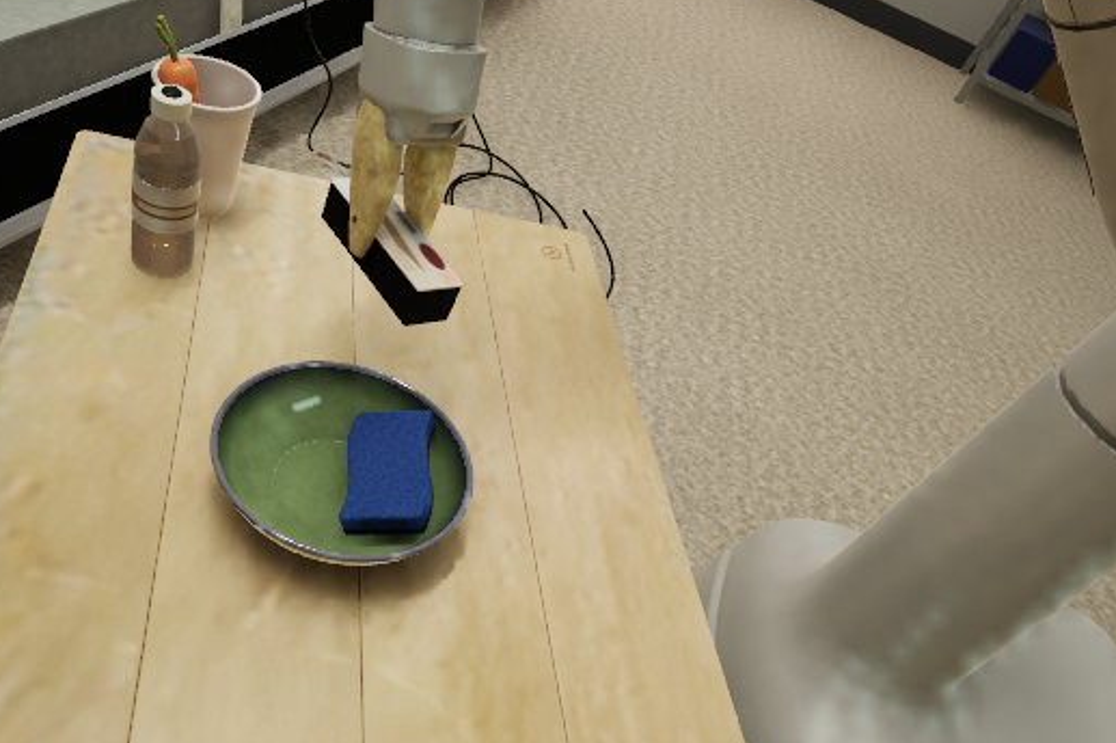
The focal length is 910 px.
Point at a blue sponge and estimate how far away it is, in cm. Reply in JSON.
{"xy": [378, 471], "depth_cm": 72.3}
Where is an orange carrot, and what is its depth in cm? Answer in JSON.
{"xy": [171, 72], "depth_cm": 84.5}
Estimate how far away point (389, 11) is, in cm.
64.8
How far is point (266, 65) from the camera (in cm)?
194.1
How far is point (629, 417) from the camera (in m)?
0.920
